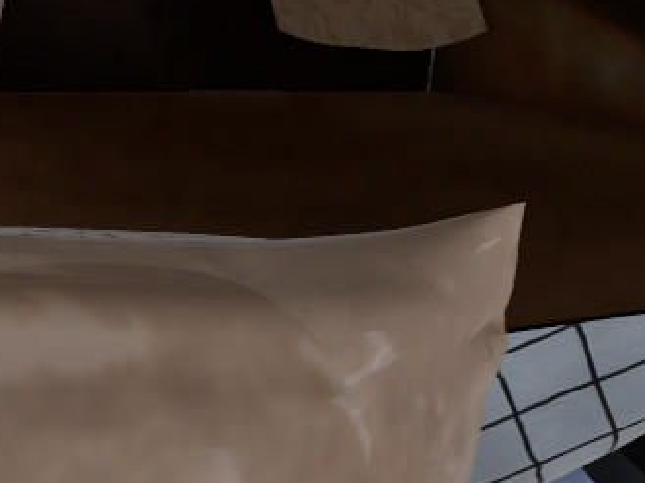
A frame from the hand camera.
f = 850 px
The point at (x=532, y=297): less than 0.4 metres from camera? yes
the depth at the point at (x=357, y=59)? about 0.444 metres
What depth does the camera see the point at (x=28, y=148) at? about 0.286 metres
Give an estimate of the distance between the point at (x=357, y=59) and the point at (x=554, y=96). about 0.119 metres
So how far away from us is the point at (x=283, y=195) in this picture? about 0.258 metres
